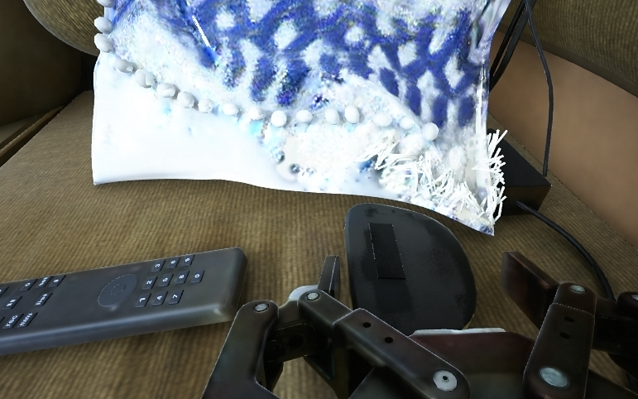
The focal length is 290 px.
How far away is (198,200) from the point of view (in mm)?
275

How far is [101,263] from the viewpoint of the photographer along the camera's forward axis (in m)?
0.241

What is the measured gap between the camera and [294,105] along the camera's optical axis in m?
0.213

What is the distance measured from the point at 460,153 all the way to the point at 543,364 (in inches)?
6.59

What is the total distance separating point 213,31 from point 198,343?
19.9cm

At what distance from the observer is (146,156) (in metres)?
0.270

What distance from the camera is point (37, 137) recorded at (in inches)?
16.55

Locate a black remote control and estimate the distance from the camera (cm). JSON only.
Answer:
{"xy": [49, 314], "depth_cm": 18.8}

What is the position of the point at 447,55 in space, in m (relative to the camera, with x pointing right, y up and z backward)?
(0.097, 0.107, -0.208)

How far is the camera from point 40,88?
0.446 meters

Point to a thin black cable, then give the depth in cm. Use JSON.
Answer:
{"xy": [506, 38], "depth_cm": 23.8}

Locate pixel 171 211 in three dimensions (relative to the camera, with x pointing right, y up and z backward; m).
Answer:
(-0.121, -0.011, -0.270)

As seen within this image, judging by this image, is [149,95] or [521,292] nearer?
[521,292]

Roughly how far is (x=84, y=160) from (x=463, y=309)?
403 millimetres

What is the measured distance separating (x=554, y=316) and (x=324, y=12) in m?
0.212

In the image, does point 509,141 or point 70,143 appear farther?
point 70,143

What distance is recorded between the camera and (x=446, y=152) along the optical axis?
20.4 cm

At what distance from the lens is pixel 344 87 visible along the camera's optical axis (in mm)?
197

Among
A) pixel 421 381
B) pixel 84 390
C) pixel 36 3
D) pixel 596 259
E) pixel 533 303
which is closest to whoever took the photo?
pixel 421 381
